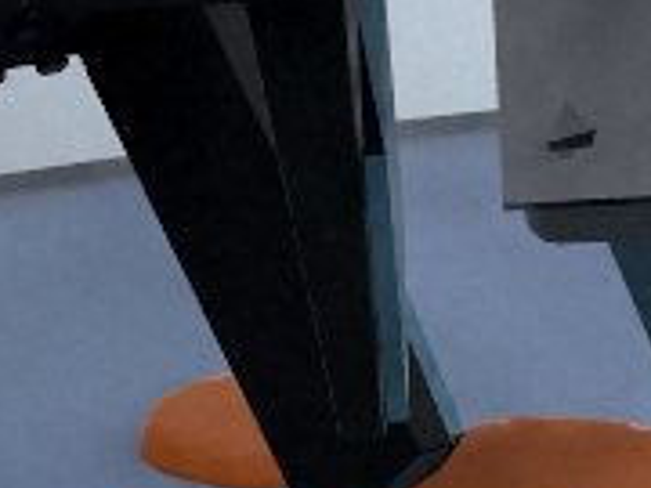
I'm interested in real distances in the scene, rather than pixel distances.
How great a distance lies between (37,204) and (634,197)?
424mm

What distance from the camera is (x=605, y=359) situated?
75.3 centimetres

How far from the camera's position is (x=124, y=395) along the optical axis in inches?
29.60

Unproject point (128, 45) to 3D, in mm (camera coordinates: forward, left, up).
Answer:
(601, 22, 22)

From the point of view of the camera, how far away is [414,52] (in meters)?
0.94

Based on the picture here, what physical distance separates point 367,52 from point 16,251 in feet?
1.11

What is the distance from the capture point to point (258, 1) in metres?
0.47

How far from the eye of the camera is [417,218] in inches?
32.35

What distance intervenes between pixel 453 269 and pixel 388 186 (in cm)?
31.2

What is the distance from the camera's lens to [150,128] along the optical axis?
602 mm

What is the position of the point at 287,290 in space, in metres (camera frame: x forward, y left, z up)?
(0.586, 0.004, -0.005)

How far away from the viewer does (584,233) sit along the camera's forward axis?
43.8 cm

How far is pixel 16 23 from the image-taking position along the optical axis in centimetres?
59.6
